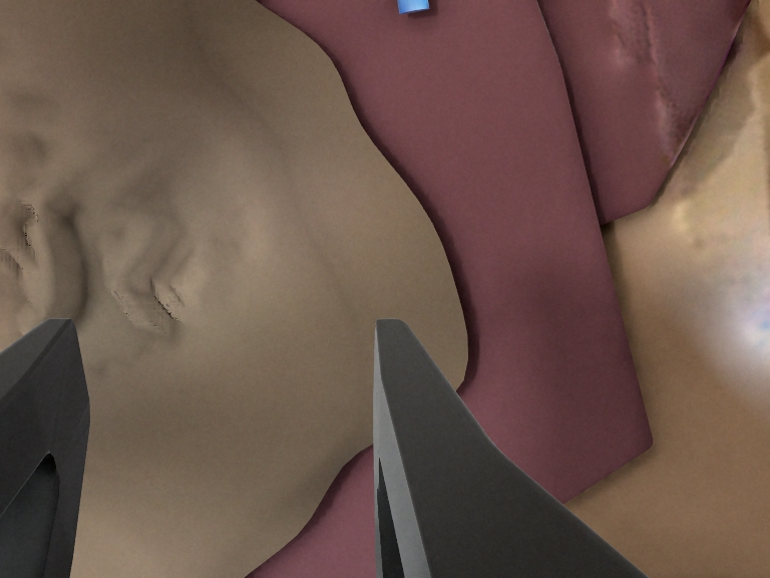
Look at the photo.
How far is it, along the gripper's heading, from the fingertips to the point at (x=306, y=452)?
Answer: 9.7 centimetres.
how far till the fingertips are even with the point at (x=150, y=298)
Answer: 10.6 centimetres.
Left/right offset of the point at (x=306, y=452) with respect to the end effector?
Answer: Right 0.4 centimetres.
